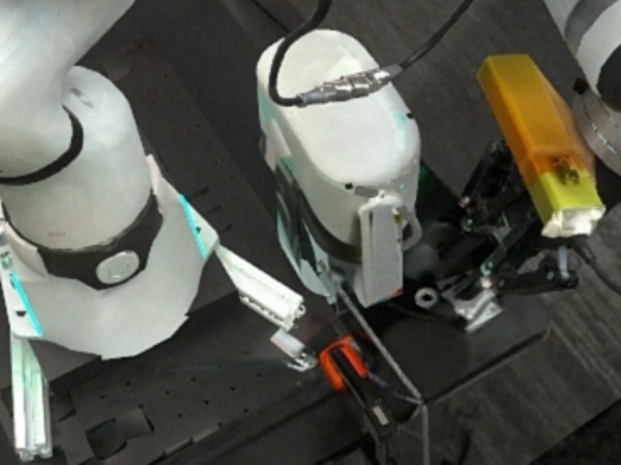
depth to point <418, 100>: 2334 mm
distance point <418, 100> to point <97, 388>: 1375 mm
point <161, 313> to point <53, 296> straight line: 89 mm
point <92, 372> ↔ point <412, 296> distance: 283 mm
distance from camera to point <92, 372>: 1030 mm
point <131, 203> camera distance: 912 mm
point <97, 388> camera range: 1065 mm
